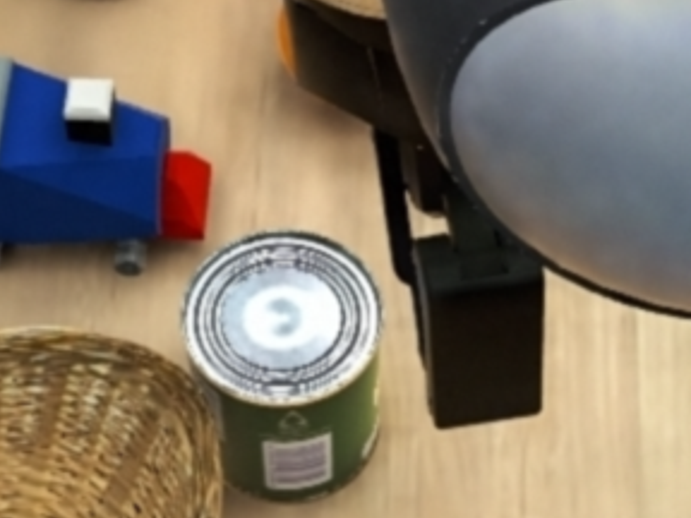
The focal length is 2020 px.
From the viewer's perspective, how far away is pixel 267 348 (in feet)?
2.169

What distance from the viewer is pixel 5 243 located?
773 millimetres

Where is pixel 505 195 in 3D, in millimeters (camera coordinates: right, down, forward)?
(22, -9, 283)

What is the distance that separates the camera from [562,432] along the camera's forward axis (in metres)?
0.727

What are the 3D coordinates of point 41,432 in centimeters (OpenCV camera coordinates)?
(-10.5, 6.0, 69.2)

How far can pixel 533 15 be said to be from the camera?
25.7 cm

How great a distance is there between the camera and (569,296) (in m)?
0.758

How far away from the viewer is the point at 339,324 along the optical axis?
667mm

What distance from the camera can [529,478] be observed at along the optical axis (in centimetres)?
71.7

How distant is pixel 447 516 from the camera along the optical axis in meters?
0.708
